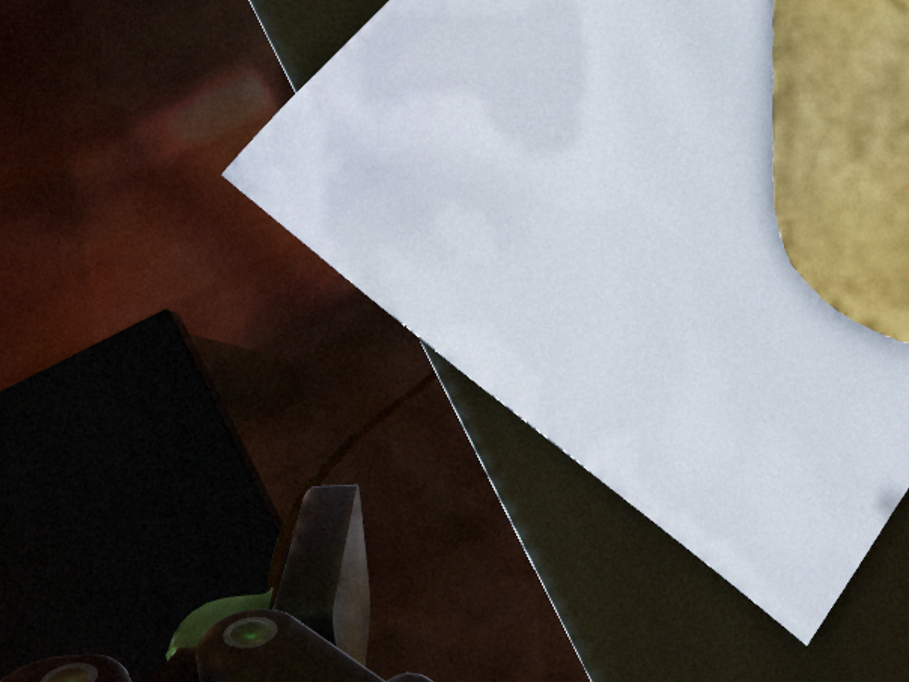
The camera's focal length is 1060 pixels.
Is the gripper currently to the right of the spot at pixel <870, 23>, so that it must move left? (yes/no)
No.
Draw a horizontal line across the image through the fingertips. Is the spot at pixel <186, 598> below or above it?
Below.
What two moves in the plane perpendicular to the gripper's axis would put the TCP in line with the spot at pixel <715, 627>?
3.9 cm right and 7.7 cm down.
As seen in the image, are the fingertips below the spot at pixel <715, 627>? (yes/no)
No.
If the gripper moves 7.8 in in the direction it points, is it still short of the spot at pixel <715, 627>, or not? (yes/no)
No.
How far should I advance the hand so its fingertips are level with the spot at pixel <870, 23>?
12.9 cm.
